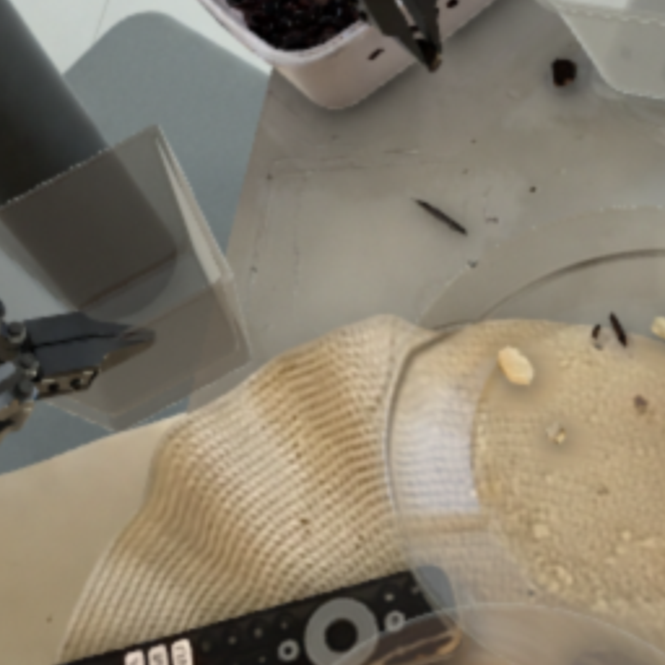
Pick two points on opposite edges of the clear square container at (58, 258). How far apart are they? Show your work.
Actual size ≈ 12.1 cm
Edge pixels: (57, 177), (175, 402)
Apparent size = √((175 - 57)² + (402 - 177)²) = 254 px
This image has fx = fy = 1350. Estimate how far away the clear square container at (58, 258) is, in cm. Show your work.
Depth = focal length · actual size / apparent size = 1350 · 12.1 / 254 = 64.3 cm
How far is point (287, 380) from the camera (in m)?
0.66
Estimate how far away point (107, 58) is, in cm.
164.3
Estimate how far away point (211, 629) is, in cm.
60.5
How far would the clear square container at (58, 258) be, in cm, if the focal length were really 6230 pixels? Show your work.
Depth = focal length · actual size / apparent size = 6230 · 12.1 / 254 = 296.8 cm
